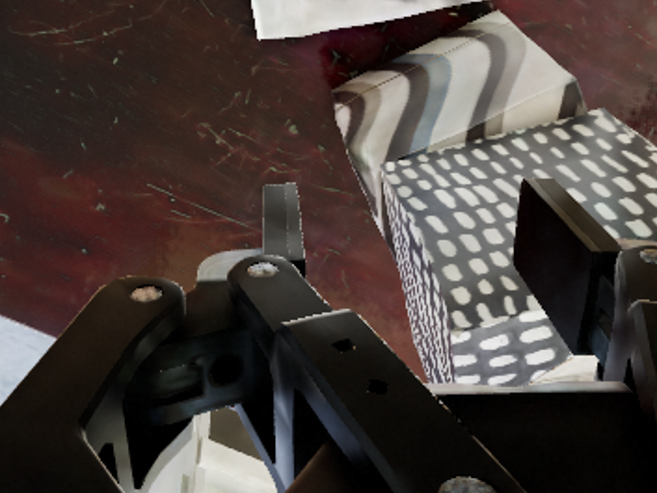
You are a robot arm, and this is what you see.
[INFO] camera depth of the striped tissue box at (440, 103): 0.39 metres
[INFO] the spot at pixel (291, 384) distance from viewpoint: 0.10 metres
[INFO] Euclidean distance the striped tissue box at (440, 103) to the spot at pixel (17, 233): 0.31 metres
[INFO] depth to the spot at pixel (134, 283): 0.12 metres
